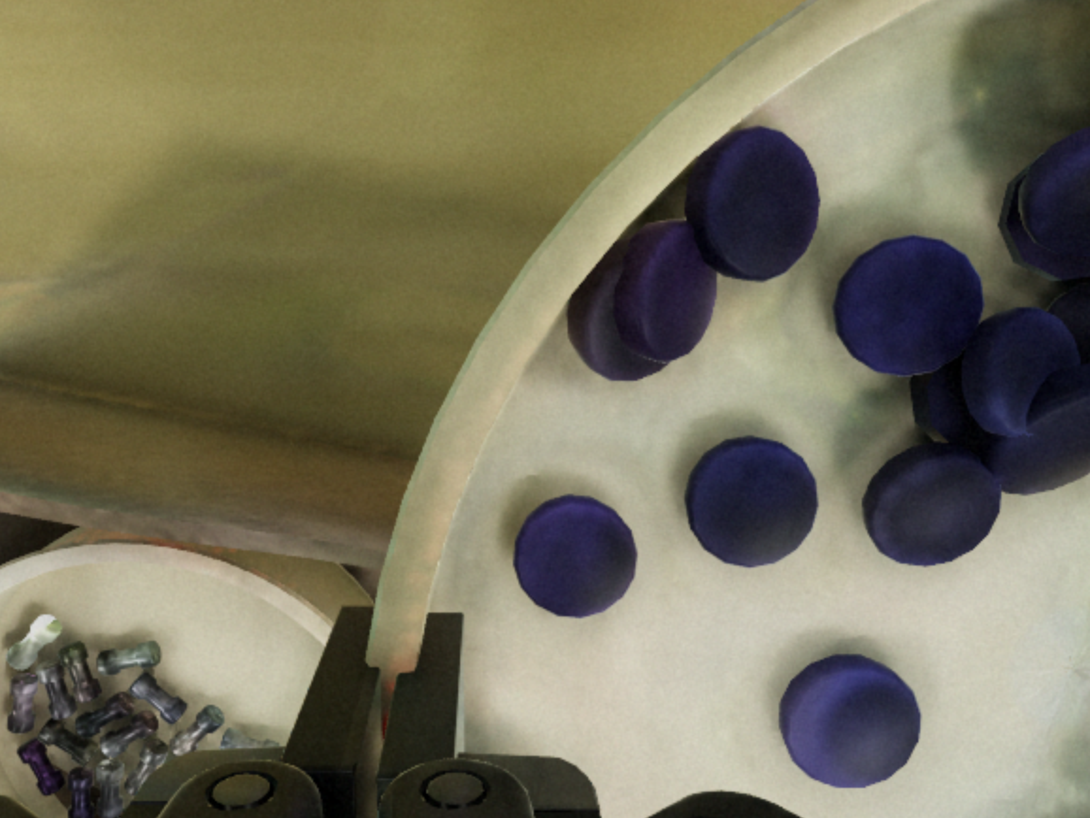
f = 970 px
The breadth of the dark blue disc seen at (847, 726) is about 1.8 centimetres.
